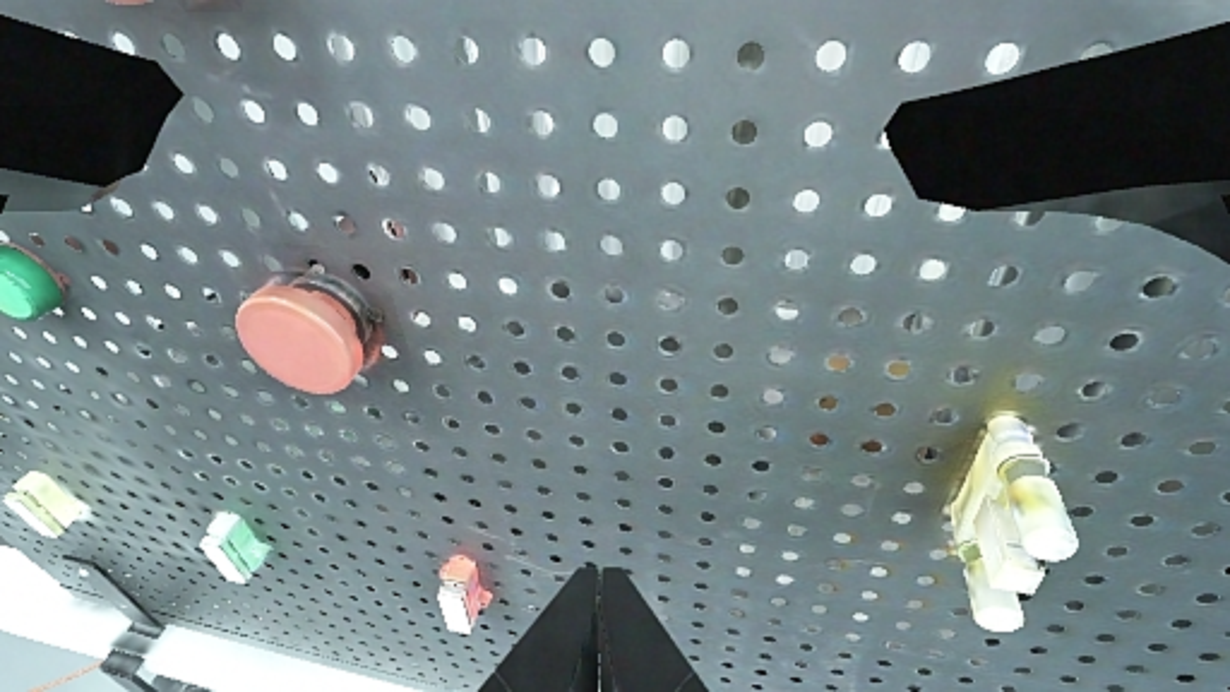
**Question:** Am I right that the red button at (287, 315) is wider than 0.016 m? Return a boolean.
**Answer:** True

**Question:** Where along the depth axis is the red button at (287, 315), counting from the camera? Reply in plain English.
**Answer:** Looking through the camera, the red button at (287, 315) is about 0.178 m away.

